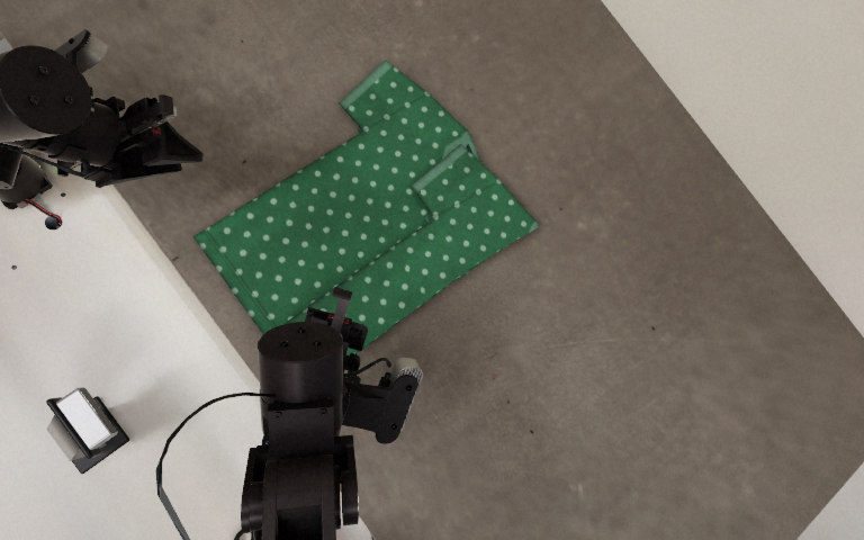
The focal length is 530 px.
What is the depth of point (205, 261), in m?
0.680
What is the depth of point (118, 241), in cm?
66.2
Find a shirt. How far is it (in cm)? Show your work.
Position in the image: (412, 163)
Edge pixels: (244, 307), (472, 135)
Size in pixels = sqrt((472 - 244)^2 + (307 - 135)^2) = 286 px
Actual size: about 39.8 cm
Depth = focal length * actual size / size in pixels = 530 * 39.8 / 286 = 73.8 cm
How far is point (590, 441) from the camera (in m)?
0.731
